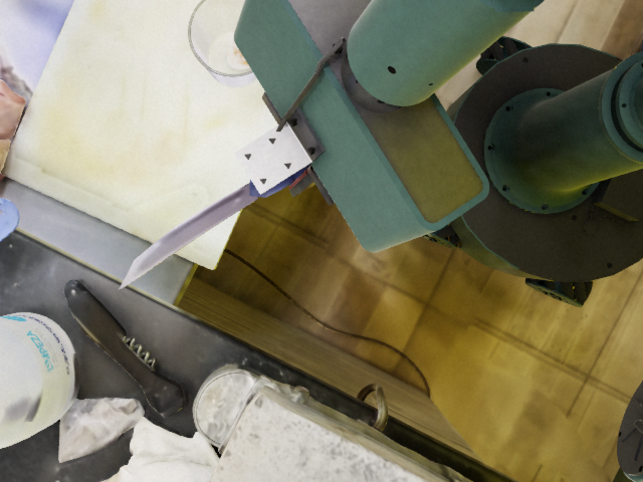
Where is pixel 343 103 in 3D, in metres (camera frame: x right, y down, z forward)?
(0.010, -0.064, 0.300)

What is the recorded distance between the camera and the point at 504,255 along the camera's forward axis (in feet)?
4.220

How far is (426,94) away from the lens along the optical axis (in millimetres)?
276

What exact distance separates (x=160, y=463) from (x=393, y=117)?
33.2 centimetres

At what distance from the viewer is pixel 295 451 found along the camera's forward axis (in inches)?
16.99

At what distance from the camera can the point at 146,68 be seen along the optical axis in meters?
0.707

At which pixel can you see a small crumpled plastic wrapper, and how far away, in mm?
(77,440), 505 mm

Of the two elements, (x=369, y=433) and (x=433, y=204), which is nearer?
(x=433, y=204)

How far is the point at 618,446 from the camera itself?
0.392 meters

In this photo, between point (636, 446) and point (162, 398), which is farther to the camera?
point (162, 398)

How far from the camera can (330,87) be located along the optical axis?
0.302 meters

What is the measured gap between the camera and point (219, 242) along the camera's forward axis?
27.88 inches

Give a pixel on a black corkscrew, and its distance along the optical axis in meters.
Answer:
(84, 309), 0.503 meters

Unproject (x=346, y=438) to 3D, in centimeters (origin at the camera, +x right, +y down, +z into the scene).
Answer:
(1.7, 13.5, 44.0)

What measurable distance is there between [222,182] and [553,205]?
80.1cm

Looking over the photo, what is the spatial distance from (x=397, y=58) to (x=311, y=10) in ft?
0.238

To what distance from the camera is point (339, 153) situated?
33.0 centimetres

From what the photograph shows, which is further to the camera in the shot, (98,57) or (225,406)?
(98,57)

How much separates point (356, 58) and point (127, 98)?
496 millimetres

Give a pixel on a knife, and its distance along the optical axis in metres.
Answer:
(230,203), 0.422 metres
